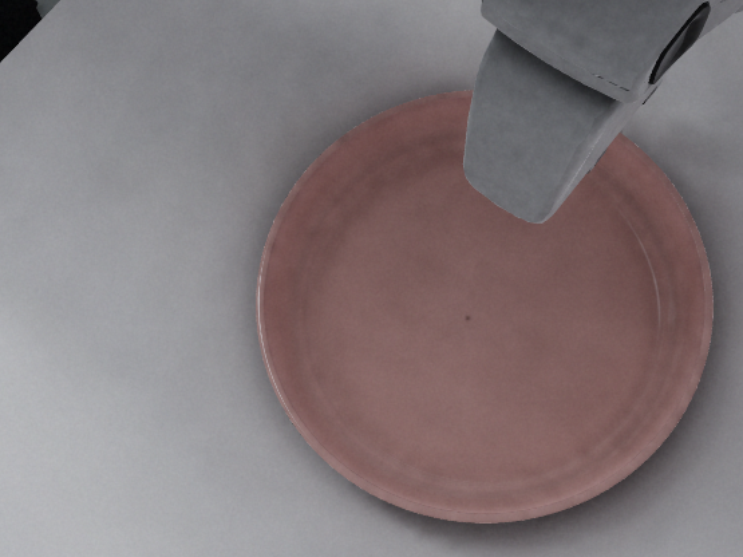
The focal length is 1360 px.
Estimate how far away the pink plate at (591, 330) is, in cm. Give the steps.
True size ≈ 19.6 cm
Opposite edges: (263, 248), (701, 376)
Apparent size = √((701 − 263)² + (376 − 248)²) = 456 px
Depth = focal length × true size / apparent size = 1360 × 19.6 / 456 = 58.5 cm
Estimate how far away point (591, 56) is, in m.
0.445
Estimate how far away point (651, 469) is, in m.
0.578
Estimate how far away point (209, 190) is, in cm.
63.5
